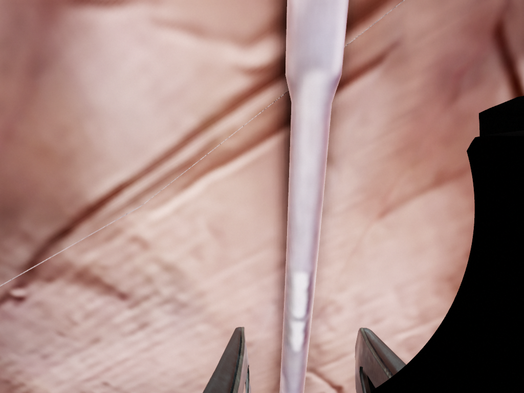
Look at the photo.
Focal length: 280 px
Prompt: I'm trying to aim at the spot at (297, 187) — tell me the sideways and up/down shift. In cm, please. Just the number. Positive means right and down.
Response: [-0.3, -5.8]

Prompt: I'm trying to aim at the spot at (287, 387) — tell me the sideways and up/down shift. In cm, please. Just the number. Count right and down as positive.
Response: [-0.2, 4.4]

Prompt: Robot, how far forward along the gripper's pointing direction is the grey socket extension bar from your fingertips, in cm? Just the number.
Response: 0.8

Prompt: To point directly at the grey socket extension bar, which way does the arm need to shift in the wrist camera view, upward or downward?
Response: up

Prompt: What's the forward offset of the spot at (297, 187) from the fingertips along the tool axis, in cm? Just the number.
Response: 1.1

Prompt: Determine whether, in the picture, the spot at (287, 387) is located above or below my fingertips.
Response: below

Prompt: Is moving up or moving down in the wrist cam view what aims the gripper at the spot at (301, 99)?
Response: up

